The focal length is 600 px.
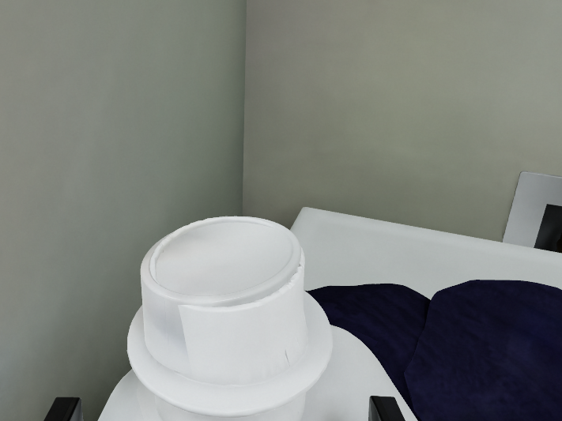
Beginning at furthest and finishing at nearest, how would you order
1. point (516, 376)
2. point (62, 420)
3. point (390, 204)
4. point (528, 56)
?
point (390, 204) > point (528, 56) > point (516, 376) > point (62, 420)

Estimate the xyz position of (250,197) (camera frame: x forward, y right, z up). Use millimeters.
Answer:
(999, -50, 22)

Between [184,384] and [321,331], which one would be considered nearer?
[184,384]

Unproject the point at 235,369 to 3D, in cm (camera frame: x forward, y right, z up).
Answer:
(17.9, -1.4, -4.7)

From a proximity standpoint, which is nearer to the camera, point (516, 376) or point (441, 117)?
point (516, 376)

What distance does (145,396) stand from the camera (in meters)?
0.219

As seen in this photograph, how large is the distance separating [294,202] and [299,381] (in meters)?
0.798

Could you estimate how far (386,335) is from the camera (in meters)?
0.416

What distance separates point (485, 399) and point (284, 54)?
1.977 feet

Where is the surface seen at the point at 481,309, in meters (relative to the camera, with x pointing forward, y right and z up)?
(0.448, 0.144, -0.071)

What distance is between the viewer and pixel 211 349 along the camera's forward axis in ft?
0.575

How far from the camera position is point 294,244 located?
198 millimetres

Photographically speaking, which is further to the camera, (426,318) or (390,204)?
(390,204)

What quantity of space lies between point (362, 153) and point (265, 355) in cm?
74.9

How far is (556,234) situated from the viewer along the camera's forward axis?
0.979 m

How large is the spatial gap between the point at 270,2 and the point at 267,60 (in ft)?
0.268

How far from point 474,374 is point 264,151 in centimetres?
60.4

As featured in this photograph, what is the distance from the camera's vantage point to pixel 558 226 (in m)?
0.972

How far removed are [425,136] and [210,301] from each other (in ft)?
2.452

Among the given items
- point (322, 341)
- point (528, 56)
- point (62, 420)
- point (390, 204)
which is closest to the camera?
point (62, 420)

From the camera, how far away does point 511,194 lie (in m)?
0.879

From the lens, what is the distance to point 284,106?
90.7 cm

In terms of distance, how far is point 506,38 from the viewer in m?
0.783
